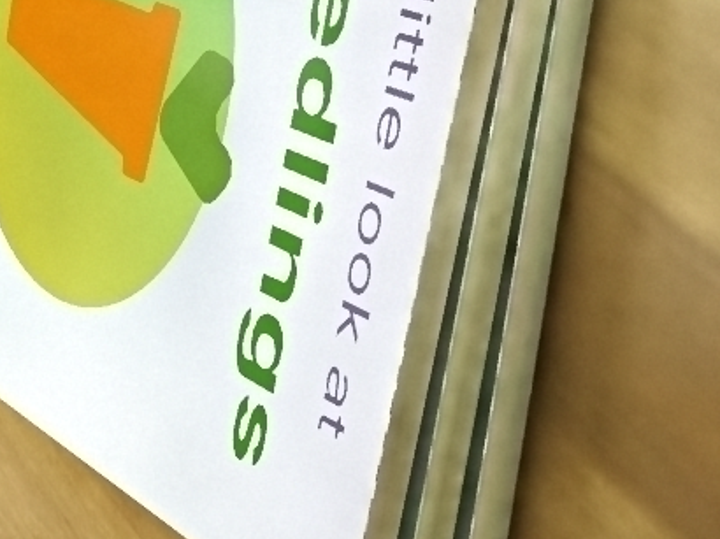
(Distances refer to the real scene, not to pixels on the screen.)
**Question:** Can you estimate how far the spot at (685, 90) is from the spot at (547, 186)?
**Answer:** 17 millimetres

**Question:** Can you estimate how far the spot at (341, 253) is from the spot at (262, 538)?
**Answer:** 33 millimetres

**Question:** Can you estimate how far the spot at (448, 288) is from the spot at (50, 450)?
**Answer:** 111 millimetres

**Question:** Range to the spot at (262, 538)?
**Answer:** 187 millimetres

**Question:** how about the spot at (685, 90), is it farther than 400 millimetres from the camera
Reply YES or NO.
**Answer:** NO

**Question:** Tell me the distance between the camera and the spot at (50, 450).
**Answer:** 266 millimetres

